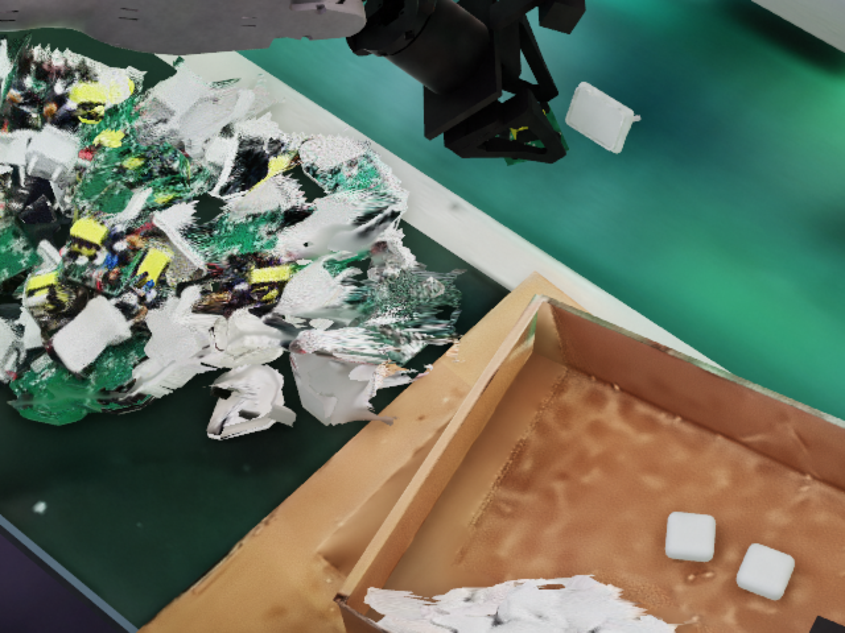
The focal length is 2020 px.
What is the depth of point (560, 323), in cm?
131.2
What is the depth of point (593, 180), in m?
1.447
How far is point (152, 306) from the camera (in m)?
1.342
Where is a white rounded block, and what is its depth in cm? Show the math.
Location: (761, 572)
Edge pixels: (742, 562), (788, 580)
Size in pixels = √((788 − 742)² + (580 − 562)²) = 49 px
Real size ≈ 3.0 cm
Distance from the camera = focal length × real size ÷ size in pixels = 2020 × 3.0 ÷ 49 = 123.7 cm
